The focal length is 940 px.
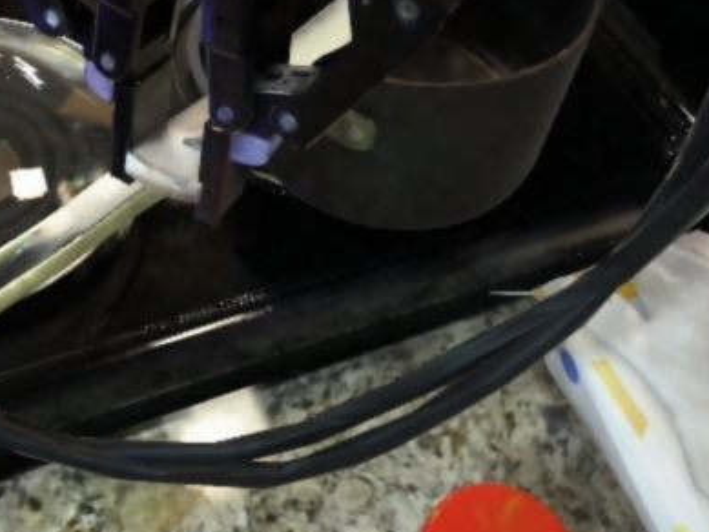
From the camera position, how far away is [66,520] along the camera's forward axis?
1.514ft

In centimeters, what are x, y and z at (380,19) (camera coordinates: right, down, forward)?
(0.5, -5.6, 21.5)

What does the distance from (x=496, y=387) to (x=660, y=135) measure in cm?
47.3

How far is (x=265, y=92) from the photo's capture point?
0.815 feet

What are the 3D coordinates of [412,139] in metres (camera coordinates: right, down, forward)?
(0.027, -0.059, 0.448)

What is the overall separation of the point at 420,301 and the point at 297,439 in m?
0.35

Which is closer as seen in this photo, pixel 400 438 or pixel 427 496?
pixel 400 438

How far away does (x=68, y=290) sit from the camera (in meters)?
0.46

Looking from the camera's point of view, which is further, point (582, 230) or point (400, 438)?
point (582, 230)

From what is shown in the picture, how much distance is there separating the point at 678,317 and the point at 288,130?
323mm

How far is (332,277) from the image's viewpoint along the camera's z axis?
49.6 cm

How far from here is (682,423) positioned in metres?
0.48

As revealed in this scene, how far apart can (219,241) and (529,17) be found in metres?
0.22

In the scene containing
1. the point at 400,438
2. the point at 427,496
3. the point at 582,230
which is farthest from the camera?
the point at 582,230

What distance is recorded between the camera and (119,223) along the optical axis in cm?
37.4

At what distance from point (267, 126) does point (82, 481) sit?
290mm

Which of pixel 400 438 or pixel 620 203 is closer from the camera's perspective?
pixel 400 438

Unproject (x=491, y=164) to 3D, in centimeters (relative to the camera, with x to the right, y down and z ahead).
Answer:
(6.7, -5.0, 47.8)

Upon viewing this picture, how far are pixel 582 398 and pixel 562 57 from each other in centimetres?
18.0

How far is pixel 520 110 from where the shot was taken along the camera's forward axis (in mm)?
453

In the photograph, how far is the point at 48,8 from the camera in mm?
252

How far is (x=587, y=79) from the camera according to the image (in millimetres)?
621

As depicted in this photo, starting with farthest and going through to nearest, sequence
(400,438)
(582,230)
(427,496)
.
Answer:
(582,230)
(427,496)
(400,438)
